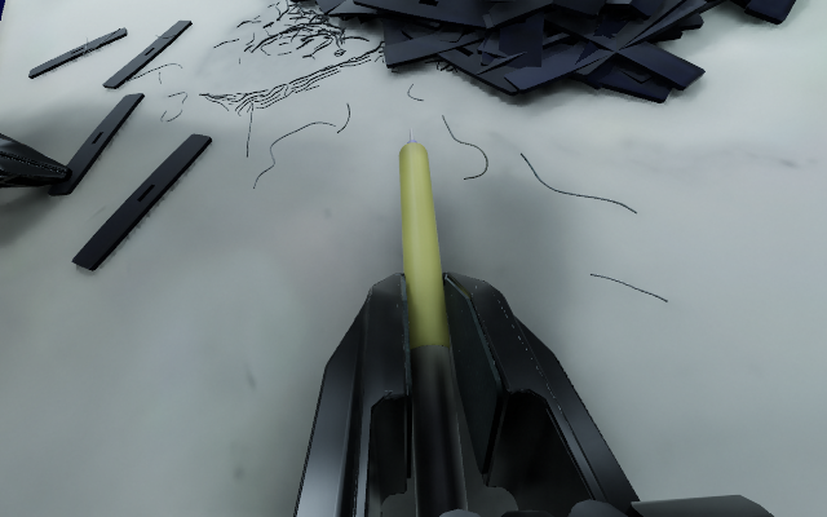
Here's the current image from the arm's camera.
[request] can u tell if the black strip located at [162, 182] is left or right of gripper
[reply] left
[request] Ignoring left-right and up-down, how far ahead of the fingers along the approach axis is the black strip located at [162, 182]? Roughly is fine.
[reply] about 0.10 metres
